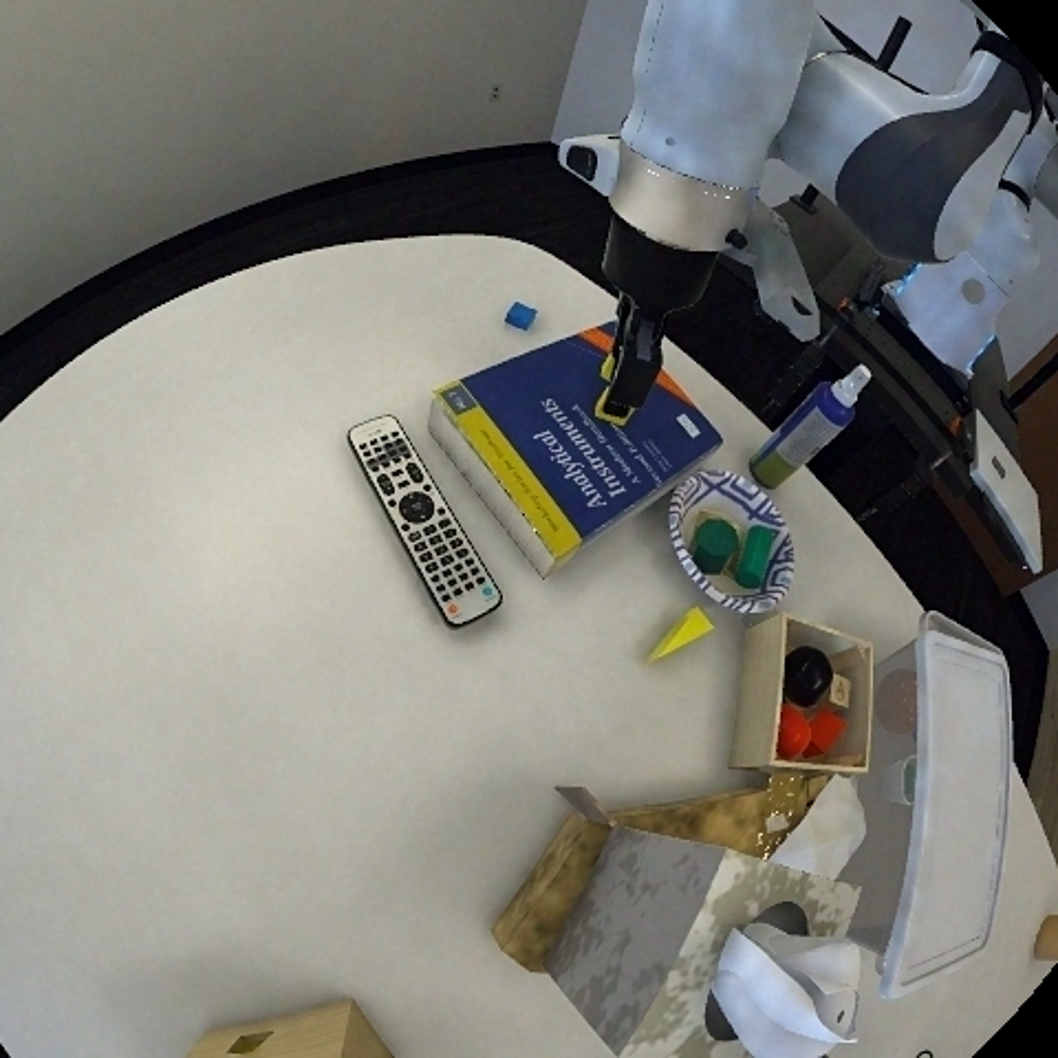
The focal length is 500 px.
The tissue box located at <759, 981> — depth?
=> Roughly 118 mm from the viewpoint.
Verify: width of the remote control > 30 mm? True or false?
=> True
What is the true 3D distance from the remote control located at <428, 530> to the tissue box located at <759, 981>?
=> Looks like 369 mm.
Estimate the distance that separates the brown cardboard located at <765, 825> and the patterned paper bowl located at <750, 505>.
=> 312 mm
